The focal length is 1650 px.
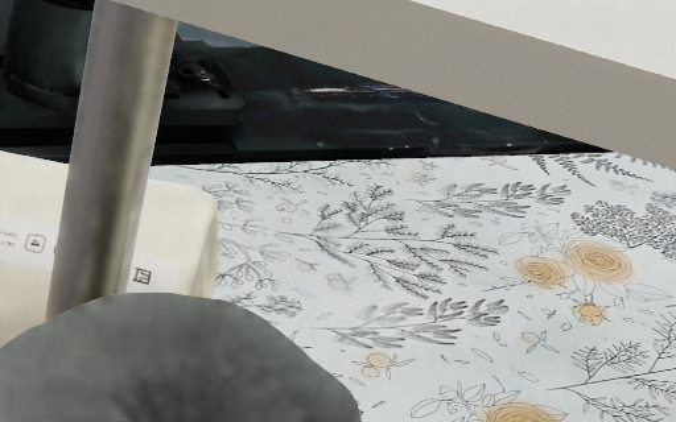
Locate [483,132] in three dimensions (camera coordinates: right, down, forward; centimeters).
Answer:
(8.9, -4.8, 100.8)

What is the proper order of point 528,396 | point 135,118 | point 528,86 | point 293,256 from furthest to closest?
1. point 293,256
2. point 528,396
3. point 135,118
4. point 528,86

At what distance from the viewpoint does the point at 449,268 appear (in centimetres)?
86.5

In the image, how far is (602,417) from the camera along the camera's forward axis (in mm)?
784

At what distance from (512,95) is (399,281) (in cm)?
57.7

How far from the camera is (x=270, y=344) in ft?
1.55

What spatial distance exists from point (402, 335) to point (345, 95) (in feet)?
0.80

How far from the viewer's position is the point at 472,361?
2.619 feet

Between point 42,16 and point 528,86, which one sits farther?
point 42,16

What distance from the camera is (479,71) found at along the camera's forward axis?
0.27 m

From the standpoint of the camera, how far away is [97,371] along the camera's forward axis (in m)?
0.44

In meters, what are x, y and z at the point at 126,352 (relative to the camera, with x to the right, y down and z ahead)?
(-0.059, 0.039, 0.456)

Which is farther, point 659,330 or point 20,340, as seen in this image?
point 659,330

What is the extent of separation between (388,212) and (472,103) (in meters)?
0.63

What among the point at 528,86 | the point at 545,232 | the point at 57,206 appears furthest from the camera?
the point at 545,232

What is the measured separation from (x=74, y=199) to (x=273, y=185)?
1.302 feet

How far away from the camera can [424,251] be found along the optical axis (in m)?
0.87

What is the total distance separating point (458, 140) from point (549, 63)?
0.73 meters

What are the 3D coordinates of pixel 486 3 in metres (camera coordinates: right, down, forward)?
(0.024, -0.034, 0.271)

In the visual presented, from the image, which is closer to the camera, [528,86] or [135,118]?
[528,86]

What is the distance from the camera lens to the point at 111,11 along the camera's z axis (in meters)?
0.47

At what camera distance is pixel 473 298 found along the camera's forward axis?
846 mm

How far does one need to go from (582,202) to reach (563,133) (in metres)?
0.70
